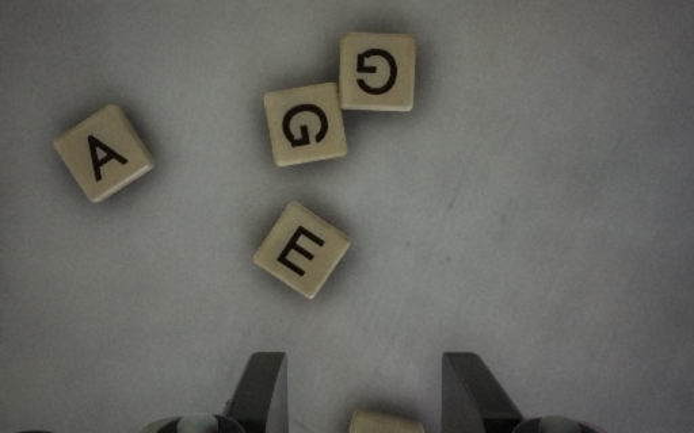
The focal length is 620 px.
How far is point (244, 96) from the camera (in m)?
0.163
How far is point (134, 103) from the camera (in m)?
0.163
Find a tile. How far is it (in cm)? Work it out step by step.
Position in the image: (117, 156)
Edge pixels: (83, 121), (125, 185)
Apparent size = sqrt((125 - 83)**2 + (185 - 121)**2) = 77 px
Actual size ~ 1.9 cm
Depth = focal length * actual size / apparent size = 620 * 1.9 / 77 = 15.3 cm
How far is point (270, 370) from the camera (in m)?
0.109
